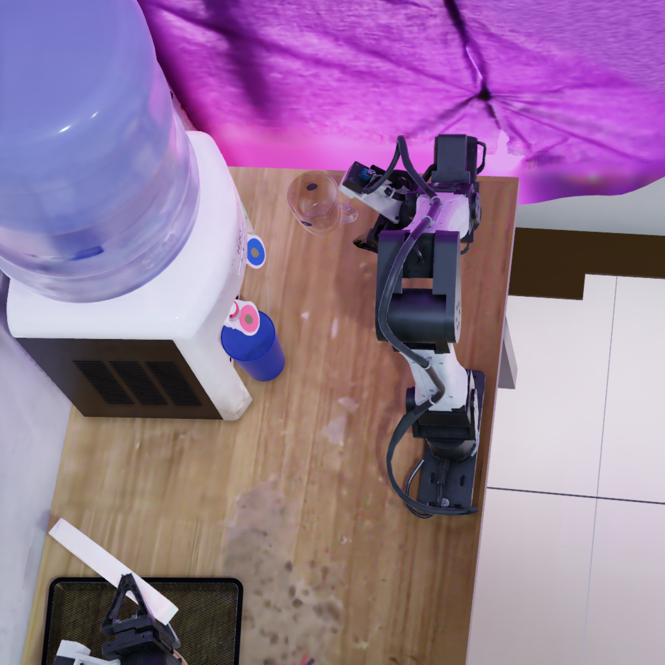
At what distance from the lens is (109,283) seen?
6.217 feet

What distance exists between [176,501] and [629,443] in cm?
98.1

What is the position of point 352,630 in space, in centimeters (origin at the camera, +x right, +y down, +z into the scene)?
(2.6, 39.0, 218.7)

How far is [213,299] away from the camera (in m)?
2.024

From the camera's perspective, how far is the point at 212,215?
203.8 cm

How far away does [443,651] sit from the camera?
84.86 inches

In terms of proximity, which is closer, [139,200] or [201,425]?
[139,200]

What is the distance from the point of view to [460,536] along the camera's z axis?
7.237 ft

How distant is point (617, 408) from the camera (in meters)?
2.966

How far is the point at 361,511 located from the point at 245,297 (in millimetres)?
363

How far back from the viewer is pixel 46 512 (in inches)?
91.23

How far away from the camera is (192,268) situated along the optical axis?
2.013m

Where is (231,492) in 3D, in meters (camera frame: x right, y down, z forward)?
(-0.138, 0.219, 2.284)

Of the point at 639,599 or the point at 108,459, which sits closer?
the point at 108,459

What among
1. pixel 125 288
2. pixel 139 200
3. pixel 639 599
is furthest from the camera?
pixel 639 599

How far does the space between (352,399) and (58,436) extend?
41.8cm

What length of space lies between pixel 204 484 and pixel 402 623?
0.338 m
